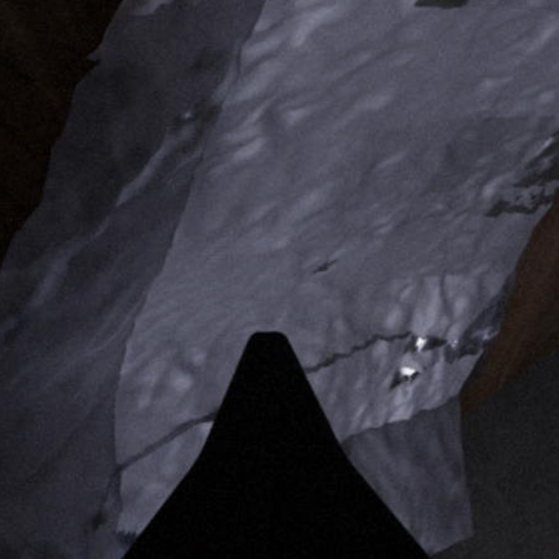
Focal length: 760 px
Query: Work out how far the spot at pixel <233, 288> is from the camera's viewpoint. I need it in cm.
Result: 20.7 centimetres
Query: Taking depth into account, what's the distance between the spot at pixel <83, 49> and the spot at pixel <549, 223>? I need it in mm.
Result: 558 millimetres
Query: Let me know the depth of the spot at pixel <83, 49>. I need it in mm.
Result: 237 millimetres
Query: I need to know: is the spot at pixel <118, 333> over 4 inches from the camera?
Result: yes
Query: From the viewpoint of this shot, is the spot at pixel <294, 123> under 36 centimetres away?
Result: yes
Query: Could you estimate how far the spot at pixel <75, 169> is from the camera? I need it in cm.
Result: 11.1 centimetres
